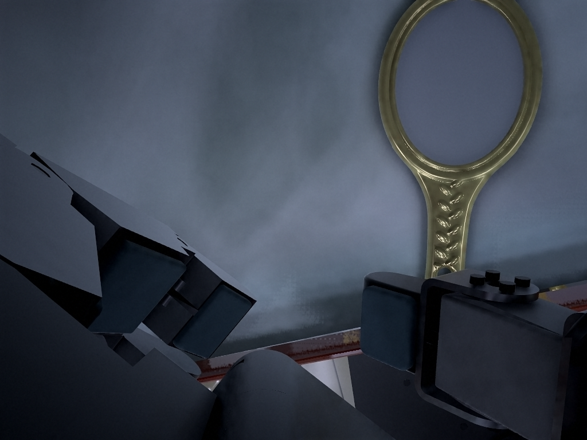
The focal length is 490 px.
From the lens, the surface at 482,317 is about 4.8 inches away.
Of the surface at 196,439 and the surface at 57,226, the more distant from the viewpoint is the surface at 57,226.
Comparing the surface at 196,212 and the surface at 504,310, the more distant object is the surface at 196,212.
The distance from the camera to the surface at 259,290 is 9.2 inches.
